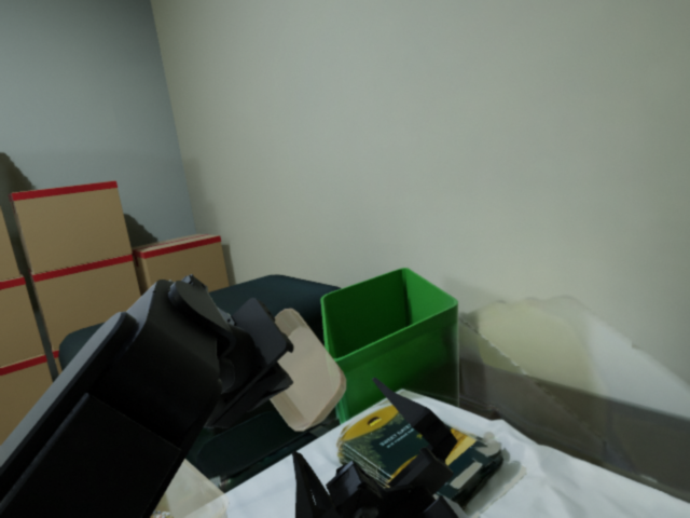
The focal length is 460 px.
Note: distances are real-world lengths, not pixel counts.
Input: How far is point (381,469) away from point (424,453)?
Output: Straight line: 39.8 cm.
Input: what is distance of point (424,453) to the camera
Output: Roughly 35.8 cm from the viewpoint.
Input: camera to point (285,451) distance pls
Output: 121.2 cm or so.
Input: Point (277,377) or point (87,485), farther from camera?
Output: Point (277,377) is further away.
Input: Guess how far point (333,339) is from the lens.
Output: Around 144.6 cm.
